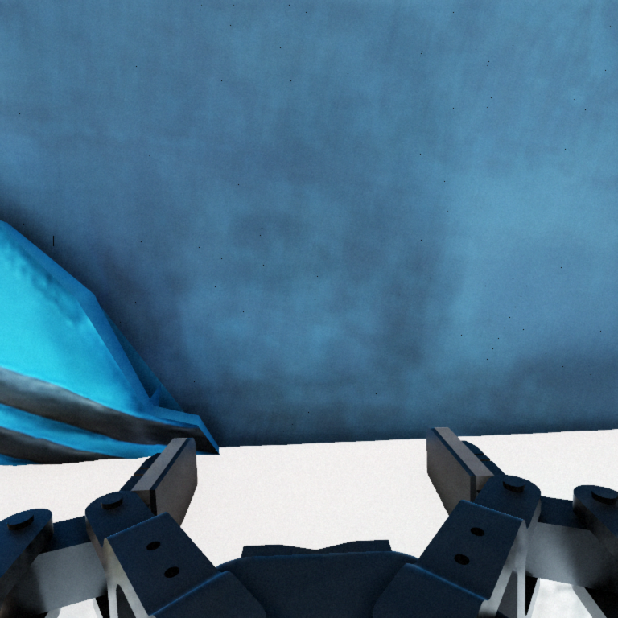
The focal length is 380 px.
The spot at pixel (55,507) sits 13 cm from the camera.
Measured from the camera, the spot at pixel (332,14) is 13 cm away.
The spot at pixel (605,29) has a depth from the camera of 13 cm.
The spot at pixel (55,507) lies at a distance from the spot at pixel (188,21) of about 17 cm.
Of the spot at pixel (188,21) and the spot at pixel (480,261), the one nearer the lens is the spot at pixel (188,21).
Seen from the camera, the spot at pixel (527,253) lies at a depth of 15 cm.
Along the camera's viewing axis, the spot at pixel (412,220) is 14 cm out.
